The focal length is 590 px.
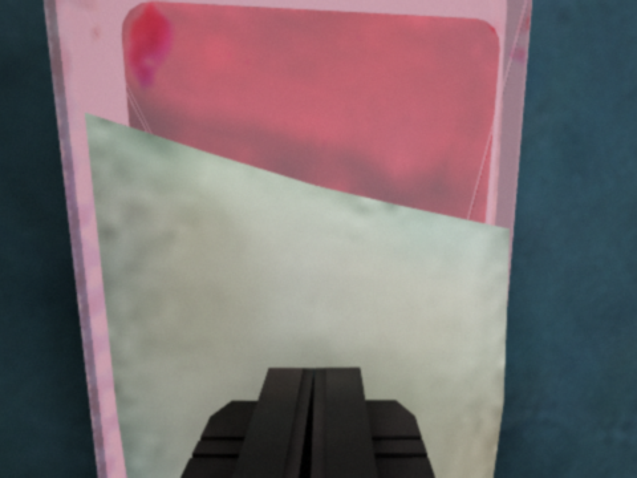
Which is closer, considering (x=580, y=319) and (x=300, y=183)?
(x=300, y=183)

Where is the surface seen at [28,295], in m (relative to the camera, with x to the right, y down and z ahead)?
(-0.057, 0.011, 0.118)

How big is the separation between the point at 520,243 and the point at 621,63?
46mm

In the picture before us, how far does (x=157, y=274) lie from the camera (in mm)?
99

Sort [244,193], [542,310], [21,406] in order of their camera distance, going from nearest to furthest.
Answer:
1. [244,193]
2. [21,406]
3. [542,310]

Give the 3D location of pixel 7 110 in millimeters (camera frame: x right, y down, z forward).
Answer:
(-57, -23, 109)

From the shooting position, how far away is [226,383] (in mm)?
107

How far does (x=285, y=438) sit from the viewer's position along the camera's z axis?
0.066 meters

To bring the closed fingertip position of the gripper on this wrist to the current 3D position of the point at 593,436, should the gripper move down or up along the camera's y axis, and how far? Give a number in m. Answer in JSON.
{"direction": "down", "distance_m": 0.023}

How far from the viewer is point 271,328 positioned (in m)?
0.106

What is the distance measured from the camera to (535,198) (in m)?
0.136

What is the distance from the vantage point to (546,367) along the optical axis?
149 millimetres

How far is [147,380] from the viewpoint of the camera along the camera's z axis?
10.4cm

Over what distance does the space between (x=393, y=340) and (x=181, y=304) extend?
4.0 centimetres

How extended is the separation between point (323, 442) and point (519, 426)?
105 mm

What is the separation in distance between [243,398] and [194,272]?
2.6cm

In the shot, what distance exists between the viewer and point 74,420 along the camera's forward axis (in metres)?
0.127

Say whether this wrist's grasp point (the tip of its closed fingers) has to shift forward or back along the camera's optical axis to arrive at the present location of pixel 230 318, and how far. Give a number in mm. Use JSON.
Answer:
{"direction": "forward", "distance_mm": 20}

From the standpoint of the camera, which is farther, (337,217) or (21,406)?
(21,406)

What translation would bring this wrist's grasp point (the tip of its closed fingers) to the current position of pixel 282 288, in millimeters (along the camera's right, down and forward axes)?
(-6, -21, 20)

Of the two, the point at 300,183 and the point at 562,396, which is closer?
the point at 300,183

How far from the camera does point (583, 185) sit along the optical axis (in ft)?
0.452

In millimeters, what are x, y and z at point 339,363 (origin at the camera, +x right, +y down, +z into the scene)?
(4, 23, 111)

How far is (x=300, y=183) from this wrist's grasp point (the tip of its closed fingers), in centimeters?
4.3

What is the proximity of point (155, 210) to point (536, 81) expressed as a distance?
0.284 ft

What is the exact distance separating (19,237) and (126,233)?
3.2cm

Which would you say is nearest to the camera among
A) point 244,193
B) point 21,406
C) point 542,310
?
point 244,193
